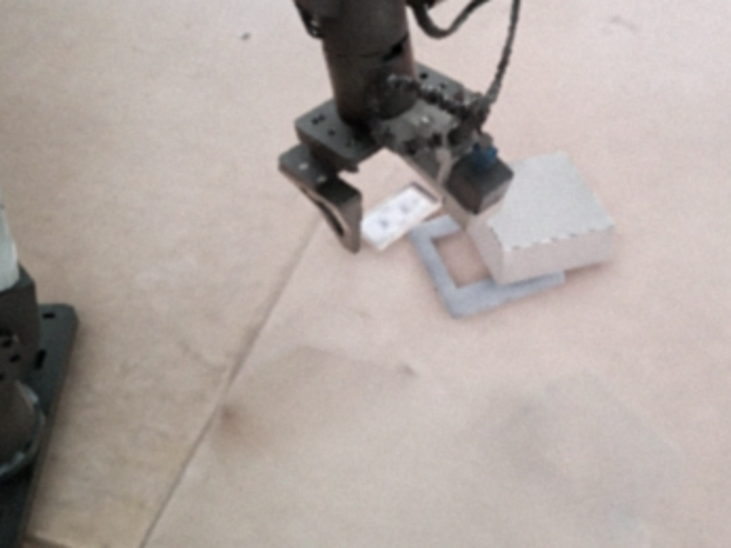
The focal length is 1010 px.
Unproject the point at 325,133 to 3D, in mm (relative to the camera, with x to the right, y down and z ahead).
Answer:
(-26, -91, 654)

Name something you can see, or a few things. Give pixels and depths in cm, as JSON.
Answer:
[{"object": "square back box", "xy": [546, 230], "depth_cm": 67.1}, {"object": "white switch rocker", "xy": [373, 230], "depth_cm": 73.6}]

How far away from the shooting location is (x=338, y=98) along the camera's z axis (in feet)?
2.118

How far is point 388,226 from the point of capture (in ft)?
2.418

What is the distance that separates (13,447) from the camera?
2.007 feet

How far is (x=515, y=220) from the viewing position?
67.8cm

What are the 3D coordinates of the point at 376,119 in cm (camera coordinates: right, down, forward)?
(0.7, -9.7, 62.3)

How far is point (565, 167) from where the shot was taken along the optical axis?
71.7cm

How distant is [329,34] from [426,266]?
18.4cm

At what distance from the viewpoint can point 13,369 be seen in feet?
1.825

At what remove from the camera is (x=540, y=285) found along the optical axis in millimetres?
689

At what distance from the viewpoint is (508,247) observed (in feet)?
2.165
